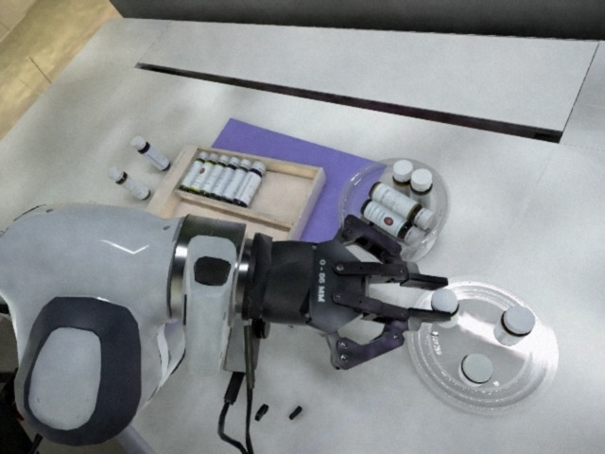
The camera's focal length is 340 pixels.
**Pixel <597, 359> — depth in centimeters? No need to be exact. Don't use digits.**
Thirty-two centimetres.

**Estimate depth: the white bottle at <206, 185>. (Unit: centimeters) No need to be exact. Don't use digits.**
Fifty-six centimetres.

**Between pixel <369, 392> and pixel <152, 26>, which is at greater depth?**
Pixel <152, 26>.

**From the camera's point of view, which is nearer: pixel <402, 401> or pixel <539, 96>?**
Pixel <402, 401>.

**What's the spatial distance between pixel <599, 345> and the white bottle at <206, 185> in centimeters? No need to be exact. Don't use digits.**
Fifty-two centimetres.

